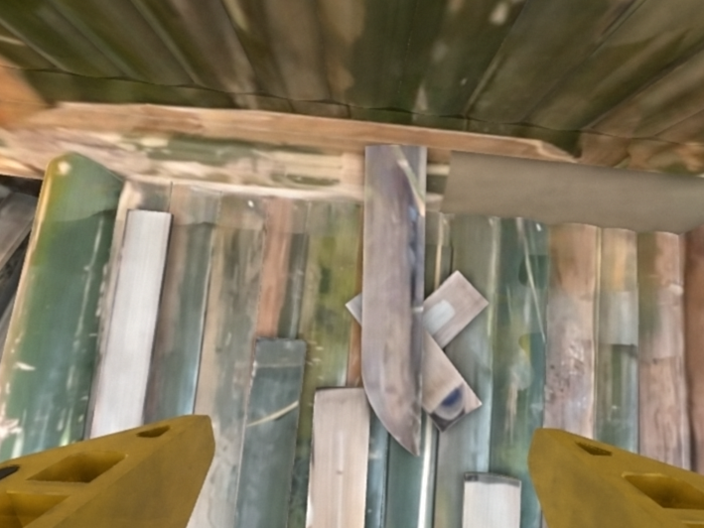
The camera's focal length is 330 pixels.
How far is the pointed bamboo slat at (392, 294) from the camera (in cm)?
29.7
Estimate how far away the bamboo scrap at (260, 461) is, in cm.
30.4
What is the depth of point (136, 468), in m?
0.062
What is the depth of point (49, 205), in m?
0.306
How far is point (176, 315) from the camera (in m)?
0.318
